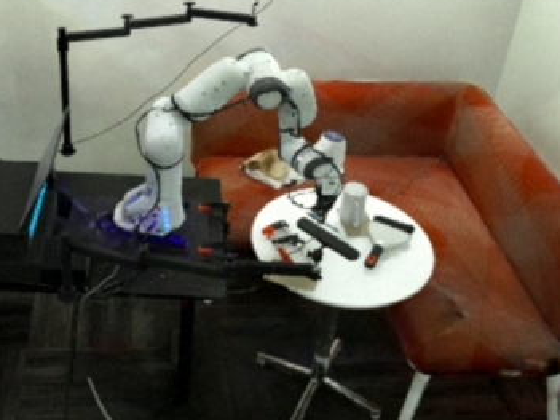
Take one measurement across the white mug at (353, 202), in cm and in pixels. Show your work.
True size: about 14.3 cm
Opposite edges: (349, 224), (357, 183)
Size in the image = sqrt((357 - 349)^2 + (224 - 183)^2) = 42 px
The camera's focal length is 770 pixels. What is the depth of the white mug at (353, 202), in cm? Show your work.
Distance from the camera = focal length * true size / size in the image = 770 * 14.3 / 42 = 262.2 cm
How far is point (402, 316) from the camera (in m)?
2.728
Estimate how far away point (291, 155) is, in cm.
246.2
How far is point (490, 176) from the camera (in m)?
3.141
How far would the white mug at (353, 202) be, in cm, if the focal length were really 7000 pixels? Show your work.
Distance from the camera = focal length * true size / size in the image = 7000 * 14.3 / 42 = 2383.3 cm
